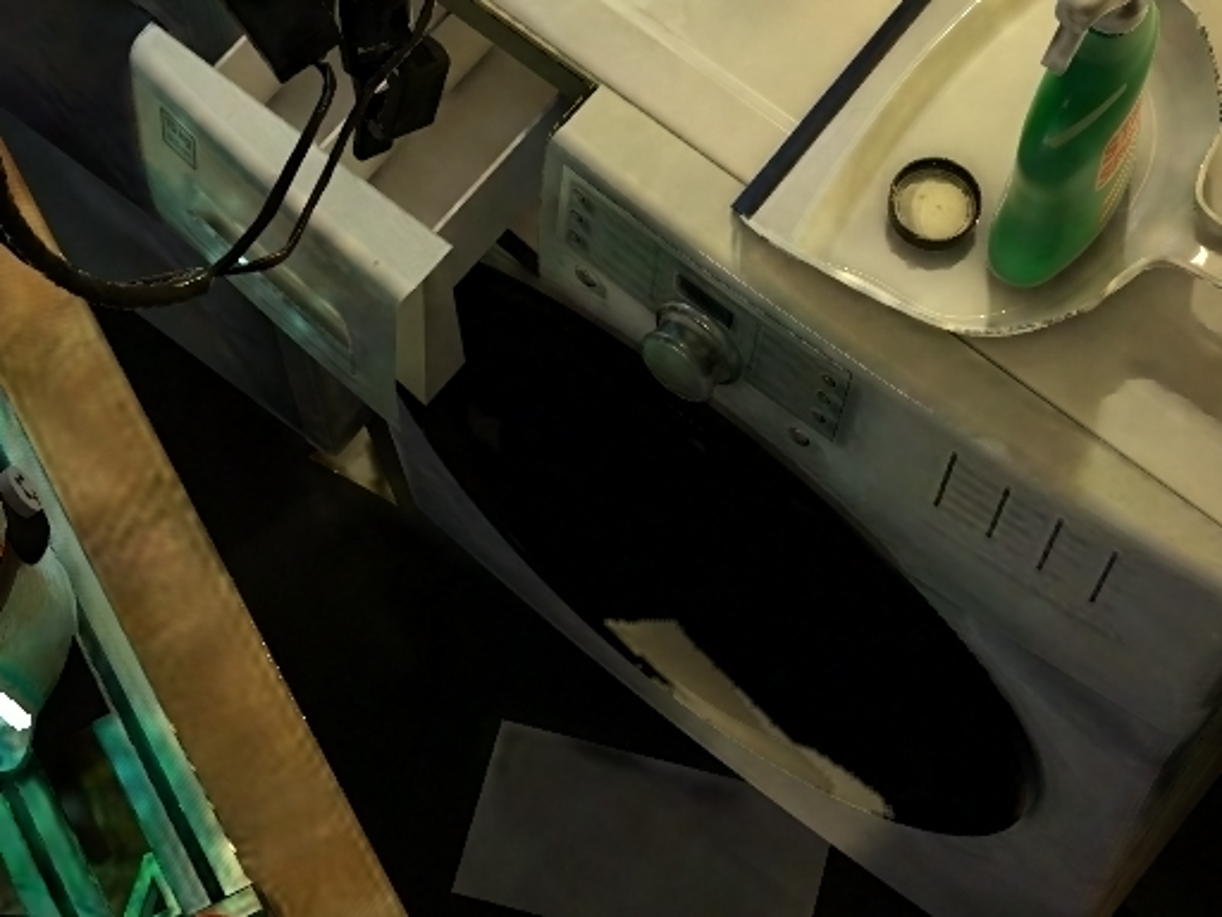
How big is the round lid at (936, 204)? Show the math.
Real span ≈ 5.0 cm
Endpoints: (887, 204), (980, 204)
Span in pixels = 980 − 887 = 93 px
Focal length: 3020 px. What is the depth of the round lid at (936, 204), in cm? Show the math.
Depth = focal length × real span / span in pixels = 3020 × 5.0 / 93 = 162.4 cm
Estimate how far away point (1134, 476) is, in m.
1.569
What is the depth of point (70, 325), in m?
1.814
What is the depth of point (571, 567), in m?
2.077
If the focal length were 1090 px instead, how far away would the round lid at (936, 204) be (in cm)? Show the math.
Depth = focal length × real span / span in pixels = 1090 × 5.0 / 93 = 58.6 cm
